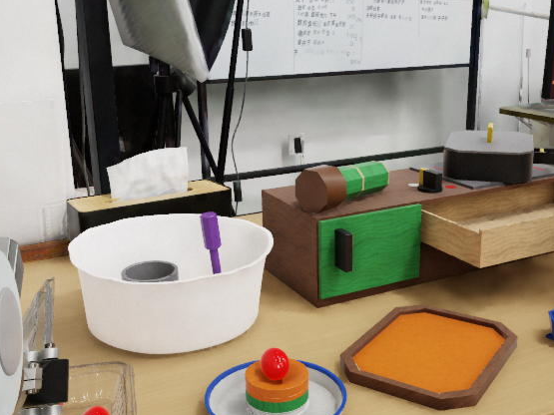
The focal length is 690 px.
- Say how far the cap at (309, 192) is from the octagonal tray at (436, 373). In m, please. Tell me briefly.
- Looks like 0.257 m.
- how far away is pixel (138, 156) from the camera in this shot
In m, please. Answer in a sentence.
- It's about 1.049 m away.
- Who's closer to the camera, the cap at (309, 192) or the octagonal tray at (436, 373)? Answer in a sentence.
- That would be the octagonal tray.
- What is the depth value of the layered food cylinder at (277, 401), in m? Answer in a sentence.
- Its depth is about 0.584 m.
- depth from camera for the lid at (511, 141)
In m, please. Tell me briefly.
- 0.968 m, roughly.
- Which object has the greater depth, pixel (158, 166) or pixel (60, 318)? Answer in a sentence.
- Pixel (158, 166) is the farther one.
